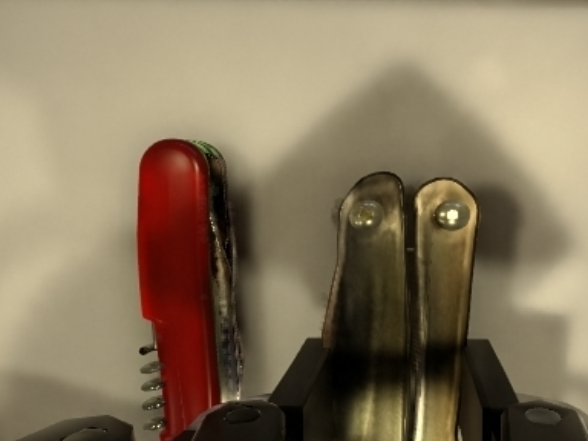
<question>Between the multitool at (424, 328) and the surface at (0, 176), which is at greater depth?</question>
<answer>The surface at (0, 176).</answer>
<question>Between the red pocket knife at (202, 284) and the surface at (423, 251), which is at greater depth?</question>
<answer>The red pocket knife at (202, 284).</answer>
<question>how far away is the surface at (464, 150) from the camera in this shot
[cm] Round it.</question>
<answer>13 centimetres.</answer>
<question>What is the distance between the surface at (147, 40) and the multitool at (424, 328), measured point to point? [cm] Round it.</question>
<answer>11 centimetres.</answer>
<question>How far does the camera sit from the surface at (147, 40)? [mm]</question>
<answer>149 millimetres.</answer>
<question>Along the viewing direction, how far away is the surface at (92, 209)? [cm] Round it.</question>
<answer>16 centimetres.</answer>
